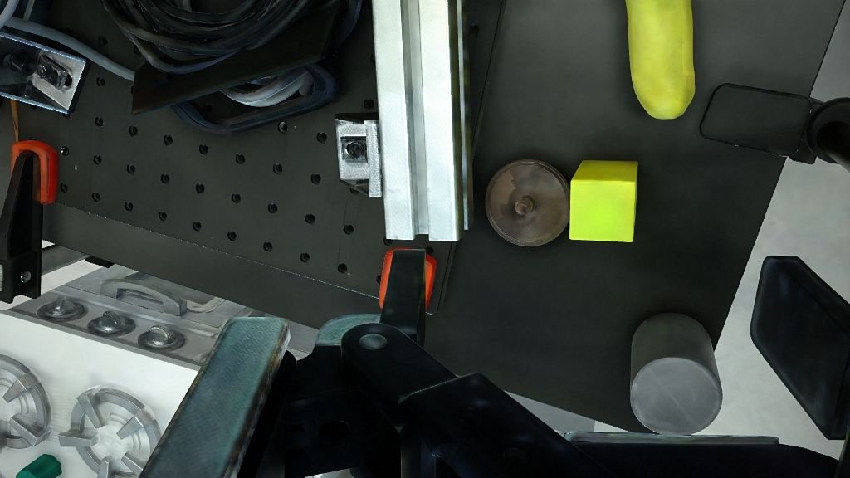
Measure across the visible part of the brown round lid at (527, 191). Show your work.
Real size ≈ 4.9 cm
Edges: (527, 159), (527, 246)
Apparent size = 246 − 159 = 87 px
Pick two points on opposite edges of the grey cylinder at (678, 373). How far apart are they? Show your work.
Real size ≈ 4.1 cm
Edges: (630, 373), (718, 373)
Apparent size = 718 − 630 = 88 px
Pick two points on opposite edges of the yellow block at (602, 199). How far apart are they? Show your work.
Real size ≈ 3.0 cm
Edges: (570, 198), (635, 201)
Apparent size = √((635 − 570)² + (201 − 198)²) = 65 px
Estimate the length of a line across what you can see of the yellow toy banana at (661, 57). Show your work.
Real size ≈ 2.9 cm
Edges: (630, 60), (692, 56)
Apparent size = √((692 − 630)² + (60 − 56)²) = 62 px
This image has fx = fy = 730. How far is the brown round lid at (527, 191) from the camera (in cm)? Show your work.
Distance from the camera = focal length × real size / apparent size = 730 × 4.9 / 87 = 41.1 cm
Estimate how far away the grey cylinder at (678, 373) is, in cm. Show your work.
Distance from the camera = focal length × real size / apparent size = 730 × 4.1 / 88 = 34.0 cm
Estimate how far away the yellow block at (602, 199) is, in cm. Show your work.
Distance from the camera = focal length × real size / apparent size = 730 × 3.0 / 65 = 33.7 cm
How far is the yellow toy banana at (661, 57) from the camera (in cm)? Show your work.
Distance from the camera = focal length × real size / apparent size = 730 × 2.9 / 62 = 34.1 cm
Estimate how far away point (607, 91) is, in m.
0.387
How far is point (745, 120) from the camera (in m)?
0.363
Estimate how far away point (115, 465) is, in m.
0.924
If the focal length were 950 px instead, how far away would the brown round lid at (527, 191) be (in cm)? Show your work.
Distance from the camera = focal length × real size / apparent size = 950 × 4.9 / 87 = 53.5 cm
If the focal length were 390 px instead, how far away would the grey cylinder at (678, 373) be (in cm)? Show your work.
Distance from the camera = focal length × real size / apparent size = 390 × 4.1 / 88 = 18.2 cm
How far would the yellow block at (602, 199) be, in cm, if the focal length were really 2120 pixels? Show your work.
Distance from the camera = focal length × real size / apparent size = 2120 × 3.0 / 65 = 97.8 cm
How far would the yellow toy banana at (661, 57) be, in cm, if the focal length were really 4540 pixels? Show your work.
Distance from the camera = focal length × real size / apparent size = 4540 × 2.9 / 62 = 212.4 cm
